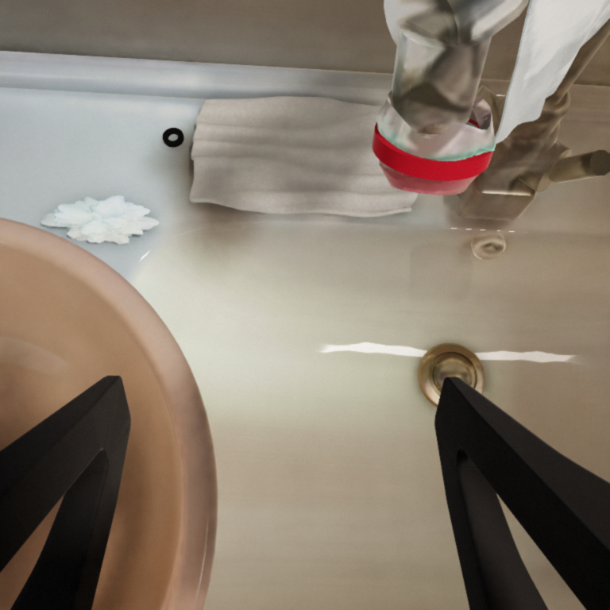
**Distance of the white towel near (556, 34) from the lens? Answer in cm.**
17.5

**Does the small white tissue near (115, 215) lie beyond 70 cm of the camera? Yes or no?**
no

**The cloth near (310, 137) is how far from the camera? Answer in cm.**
39.5

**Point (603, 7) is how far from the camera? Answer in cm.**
18.5

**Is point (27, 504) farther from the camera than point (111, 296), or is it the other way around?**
point (111, 296)

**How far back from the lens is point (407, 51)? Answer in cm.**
15.2

